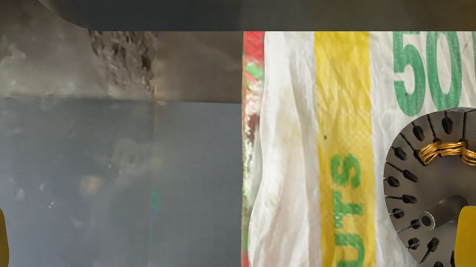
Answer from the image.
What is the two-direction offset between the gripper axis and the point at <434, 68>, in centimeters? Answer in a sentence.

The in-plane displacement from the gripper axis to the point at <434, 68> amounts to 15.7cm to the right and 3.1cm down.

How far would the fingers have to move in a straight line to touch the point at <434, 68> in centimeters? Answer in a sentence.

The gap from the gripper tips to the point at <434, 68> is around 36.1cm.

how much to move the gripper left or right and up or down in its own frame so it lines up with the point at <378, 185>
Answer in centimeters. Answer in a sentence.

To line the gripper up with the point at <378, 185> in its own frame, it should move 10.8cm to the right and 11.2cm down.

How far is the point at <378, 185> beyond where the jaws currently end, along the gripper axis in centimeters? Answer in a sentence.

The axial distance from the jaws to the point at <378, 185> is 28.1cm.

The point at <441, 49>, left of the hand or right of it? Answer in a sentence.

For alignment with the point at <441, 49>, the direction of travel is right.

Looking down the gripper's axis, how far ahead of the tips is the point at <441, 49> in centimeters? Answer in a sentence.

The approach depth from the fingertips to the point at <441, 49> is about 33.1cm.

